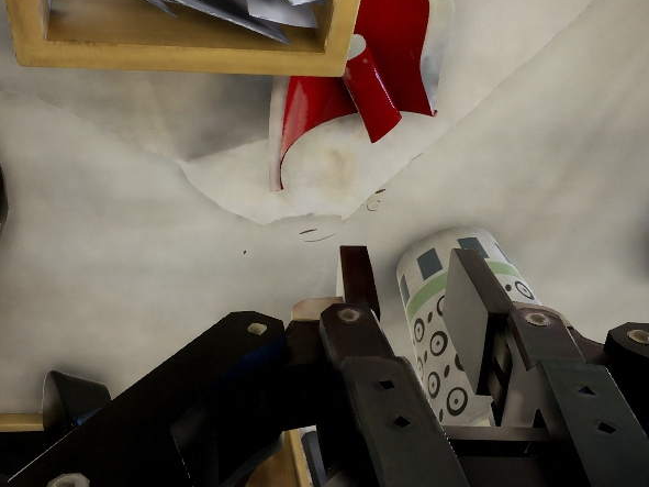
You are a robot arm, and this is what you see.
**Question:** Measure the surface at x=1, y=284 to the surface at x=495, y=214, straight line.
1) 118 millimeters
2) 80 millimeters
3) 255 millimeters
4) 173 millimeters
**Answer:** 3)

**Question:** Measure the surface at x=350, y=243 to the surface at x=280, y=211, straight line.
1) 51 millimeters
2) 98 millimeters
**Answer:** 1)

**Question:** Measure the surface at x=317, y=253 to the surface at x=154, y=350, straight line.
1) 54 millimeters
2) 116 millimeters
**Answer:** 2)

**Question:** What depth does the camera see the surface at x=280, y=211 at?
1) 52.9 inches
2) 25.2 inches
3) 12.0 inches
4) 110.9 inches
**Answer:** 3)

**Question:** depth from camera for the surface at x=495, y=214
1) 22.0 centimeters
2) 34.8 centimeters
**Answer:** 2)

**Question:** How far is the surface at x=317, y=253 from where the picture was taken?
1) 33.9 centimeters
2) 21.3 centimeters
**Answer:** 1)

